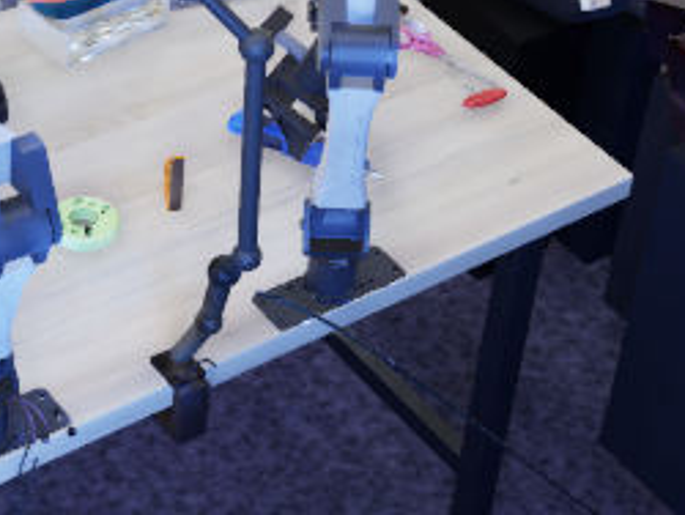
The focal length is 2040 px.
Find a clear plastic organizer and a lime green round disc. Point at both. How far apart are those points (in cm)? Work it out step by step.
Clear plastic organizer: at (154, 15), depth ≈ 297.2 cm
Lime green round disc: at (102, 234), depth ≈ 258.5 cm
Offset across the image ≈ 29.8 cm
Depth offset = 297.2 - 258.5 = 38.7 cm
Distance = sqrt(offset across the image^2 + depth offset^2) = sqrt(29.8^2 + 38.7^2) = 48.8 cm
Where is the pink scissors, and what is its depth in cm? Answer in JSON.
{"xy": [415, 26], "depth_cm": 307.4}
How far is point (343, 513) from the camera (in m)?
3.42
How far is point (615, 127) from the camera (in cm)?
382.4
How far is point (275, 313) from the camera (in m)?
2.54
